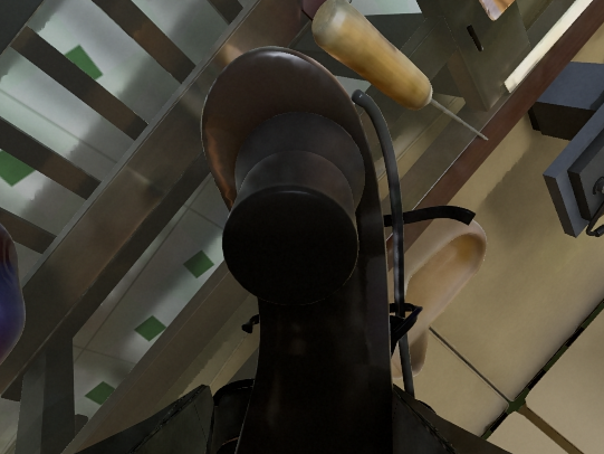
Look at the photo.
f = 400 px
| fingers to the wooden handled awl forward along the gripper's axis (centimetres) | 14 |
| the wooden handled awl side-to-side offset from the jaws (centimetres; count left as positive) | -5 |
